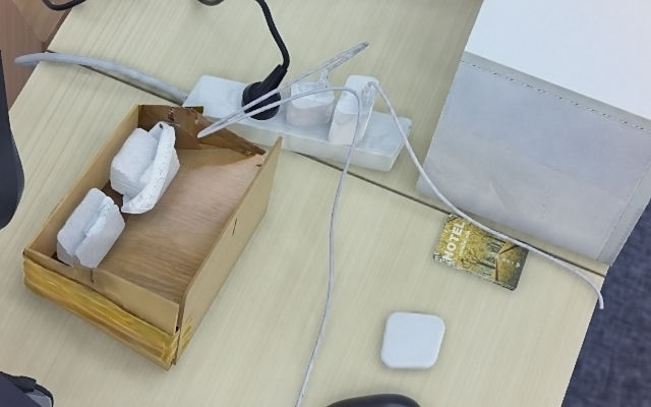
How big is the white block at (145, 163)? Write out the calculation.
Actual size ≈ 8.3 cm
Edges: (123, 199), (170, 126)
Apparent size = √((170 − 123)² + (199 − 126)²) = 87 px
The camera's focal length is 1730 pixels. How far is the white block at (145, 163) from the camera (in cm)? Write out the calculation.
Depth = focal length × actual size / apparent size = 1730 × 8.3 / 87 = 165.0 cm
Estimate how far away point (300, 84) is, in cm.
168.1
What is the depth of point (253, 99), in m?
1.686
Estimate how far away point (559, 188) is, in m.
1.630
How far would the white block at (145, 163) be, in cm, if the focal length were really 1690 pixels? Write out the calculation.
Depth = focal length × actual size / apparent size = 1690 × 8.3 / 87 = 161.2 cm
